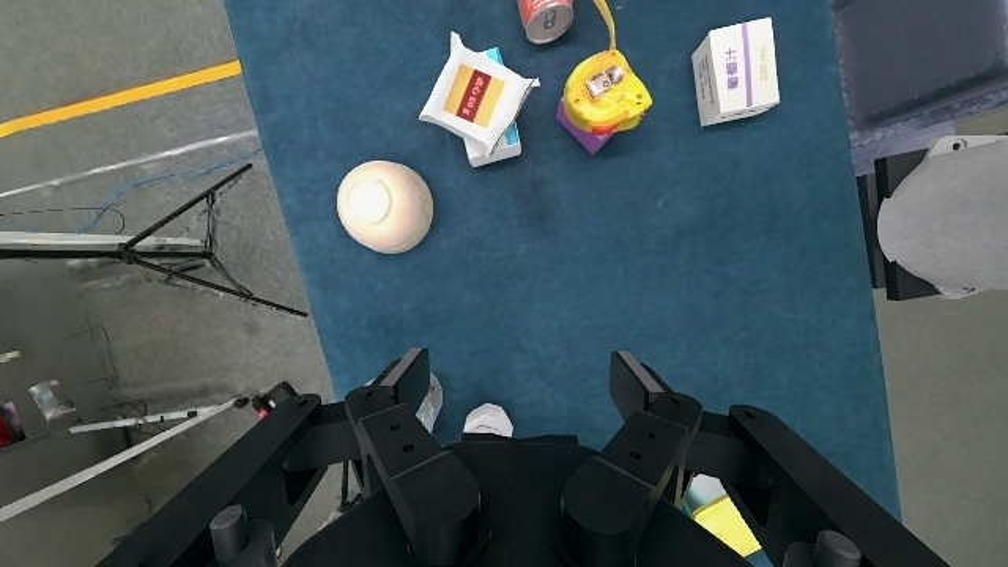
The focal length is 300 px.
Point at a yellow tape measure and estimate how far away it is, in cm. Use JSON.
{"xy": [604, 82], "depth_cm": 28.9}
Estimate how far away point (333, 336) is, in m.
0.421
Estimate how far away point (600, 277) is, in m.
0.391
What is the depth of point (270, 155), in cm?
40.3
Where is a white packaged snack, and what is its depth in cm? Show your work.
Position in the image: (490, 96)
Endpoints: (439, 77), (514, 119)
Size in the image = √((514 − 439)² + (119 − 77)²) = 86 px
True size ≈ 9.0 cm
Depth = focal length × true size / size in the image = 300 × 9.0 / 86 = 31.4 cm
